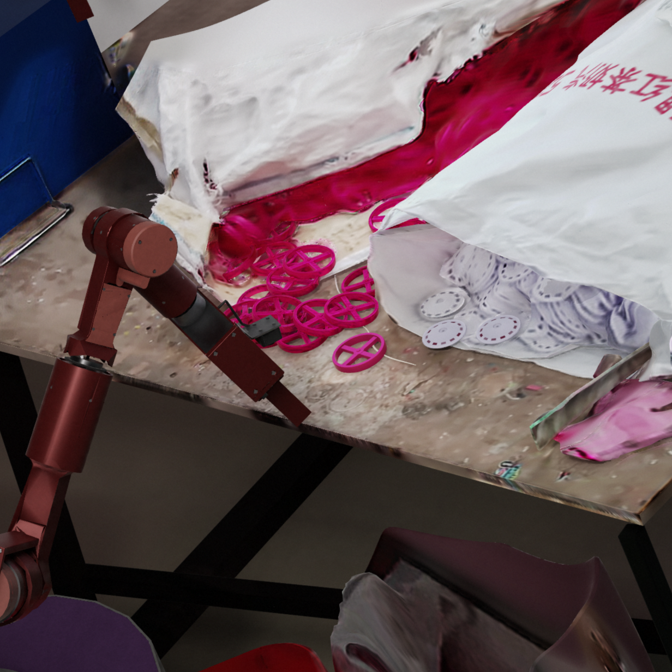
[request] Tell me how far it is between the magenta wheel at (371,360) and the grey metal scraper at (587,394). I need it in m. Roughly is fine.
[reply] 0.3 m.
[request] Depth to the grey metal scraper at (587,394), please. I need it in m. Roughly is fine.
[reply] 2.9 m.
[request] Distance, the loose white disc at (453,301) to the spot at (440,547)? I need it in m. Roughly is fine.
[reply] 0.3 m.
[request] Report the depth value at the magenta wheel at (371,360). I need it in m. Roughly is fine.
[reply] 3.1 m.
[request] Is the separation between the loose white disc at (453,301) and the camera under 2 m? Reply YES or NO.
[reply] NO.
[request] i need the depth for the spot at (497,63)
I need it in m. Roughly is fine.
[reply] 3.4 m.
